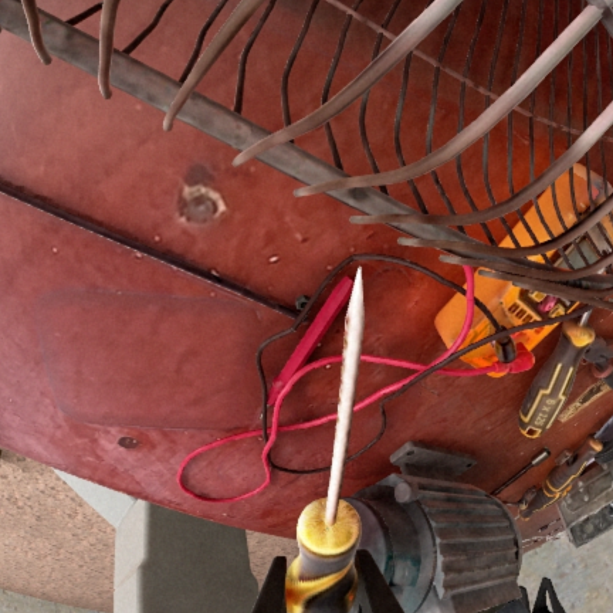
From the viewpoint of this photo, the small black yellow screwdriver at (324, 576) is 7.5 centimeters away.
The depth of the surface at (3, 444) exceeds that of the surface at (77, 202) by 6.6 centimeters.
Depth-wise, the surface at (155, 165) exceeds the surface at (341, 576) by 4.8 centimeters.
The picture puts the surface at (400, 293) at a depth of 17.8 centimeters.
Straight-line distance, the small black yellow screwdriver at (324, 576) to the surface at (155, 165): 13.0 centimeters.
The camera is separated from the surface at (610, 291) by 5.5 centimeters.
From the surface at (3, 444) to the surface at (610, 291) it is 28.8 centimeters.
